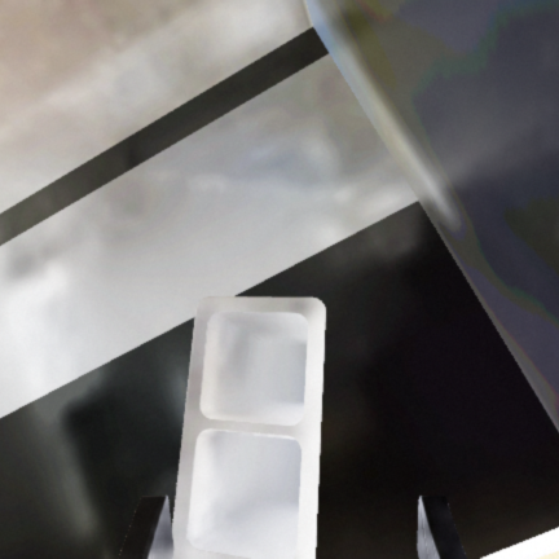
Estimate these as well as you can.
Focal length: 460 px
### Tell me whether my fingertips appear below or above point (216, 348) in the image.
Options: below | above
below

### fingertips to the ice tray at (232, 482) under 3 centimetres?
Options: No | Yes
No

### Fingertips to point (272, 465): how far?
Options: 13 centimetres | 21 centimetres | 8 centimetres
8 centimetres

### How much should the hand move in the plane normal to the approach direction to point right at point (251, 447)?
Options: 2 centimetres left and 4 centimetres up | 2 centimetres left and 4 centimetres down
2 centimetres left and 4 centimetres down

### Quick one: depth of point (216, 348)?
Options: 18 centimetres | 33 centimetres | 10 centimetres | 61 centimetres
18 centimetres

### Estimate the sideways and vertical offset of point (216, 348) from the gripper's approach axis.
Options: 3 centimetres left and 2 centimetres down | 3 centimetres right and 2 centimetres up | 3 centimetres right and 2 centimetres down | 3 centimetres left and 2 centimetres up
3 centimetres left and 2 centimetres up

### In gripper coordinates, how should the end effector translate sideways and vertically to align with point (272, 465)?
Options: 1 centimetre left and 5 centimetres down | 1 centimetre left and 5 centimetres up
1 centimetre left and 5 centimetres down

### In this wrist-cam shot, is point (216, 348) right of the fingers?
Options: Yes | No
No

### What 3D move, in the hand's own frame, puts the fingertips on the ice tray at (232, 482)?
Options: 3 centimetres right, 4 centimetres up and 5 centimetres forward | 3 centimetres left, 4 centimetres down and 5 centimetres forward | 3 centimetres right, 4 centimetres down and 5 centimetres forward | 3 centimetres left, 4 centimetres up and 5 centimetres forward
3 centimetres left, 4 centimetres down and 5 centimetres forward

